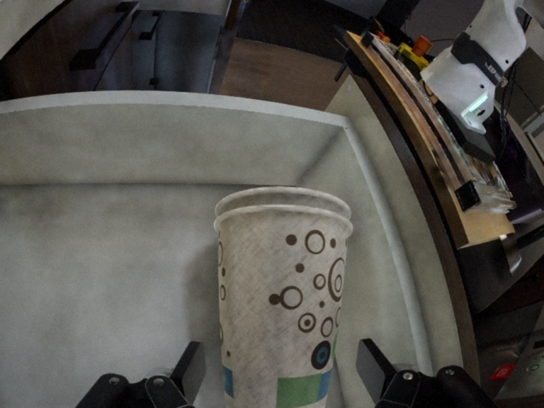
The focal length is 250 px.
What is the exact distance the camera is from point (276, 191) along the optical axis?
12.2 cm

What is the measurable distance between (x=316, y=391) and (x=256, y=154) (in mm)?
161

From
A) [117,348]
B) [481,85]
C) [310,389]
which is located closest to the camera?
[310,389]

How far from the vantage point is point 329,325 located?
0.114m

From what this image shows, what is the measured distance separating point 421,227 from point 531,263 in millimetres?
758

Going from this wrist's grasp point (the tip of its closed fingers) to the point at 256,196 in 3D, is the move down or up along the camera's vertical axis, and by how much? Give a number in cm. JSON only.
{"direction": "up", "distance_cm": 8.8}

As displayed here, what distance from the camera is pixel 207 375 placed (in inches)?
5.37

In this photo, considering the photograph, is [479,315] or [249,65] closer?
[479,315]

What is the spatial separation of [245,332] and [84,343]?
0.390ft

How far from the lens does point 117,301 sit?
0.454ft

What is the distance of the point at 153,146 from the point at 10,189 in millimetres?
155

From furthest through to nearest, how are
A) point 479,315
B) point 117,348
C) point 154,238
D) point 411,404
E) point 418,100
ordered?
point 479,315
point 418,100
point 154,238
point 117,348
point 411,404

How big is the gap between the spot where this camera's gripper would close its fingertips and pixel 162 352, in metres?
0.080

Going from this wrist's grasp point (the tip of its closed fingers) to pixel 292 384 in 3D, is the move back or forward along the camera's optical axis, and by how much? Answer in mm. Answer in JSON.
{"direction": "back", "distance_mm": 34}

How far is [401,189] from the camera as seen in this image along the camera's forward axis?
137 millimetres

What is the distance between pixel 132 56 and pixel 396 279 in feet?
2.137

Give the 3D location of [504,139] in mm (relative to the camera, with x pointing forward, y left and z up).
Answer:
(349, -496, 138)

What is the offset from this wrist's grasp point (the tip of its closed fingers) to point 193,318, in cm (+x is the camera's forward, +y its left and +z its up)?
(2.3, 6.0, 0.5)

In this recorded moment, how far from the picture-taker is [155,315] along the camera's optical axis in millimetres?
144

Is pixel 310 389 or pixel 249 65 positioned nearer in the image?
pixel 310 389

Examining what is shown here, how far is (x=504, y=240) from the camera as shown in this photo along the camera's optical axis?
33.9 centimetres

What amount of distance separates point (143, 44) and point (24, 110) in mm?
638

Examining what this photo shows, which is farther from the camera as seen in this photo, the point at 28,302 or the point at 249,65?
the point at 249,65

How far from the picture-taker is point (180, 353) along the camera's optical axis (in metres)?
0.138

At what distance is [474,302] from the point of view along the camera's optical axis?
26.7 centimetres

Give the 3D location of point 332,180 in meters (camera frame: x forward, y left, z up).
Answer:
(0.185, -0.046, 0.018)

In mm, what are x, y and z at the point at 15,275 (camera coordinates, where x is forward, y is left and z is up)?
(110, 194, -54)
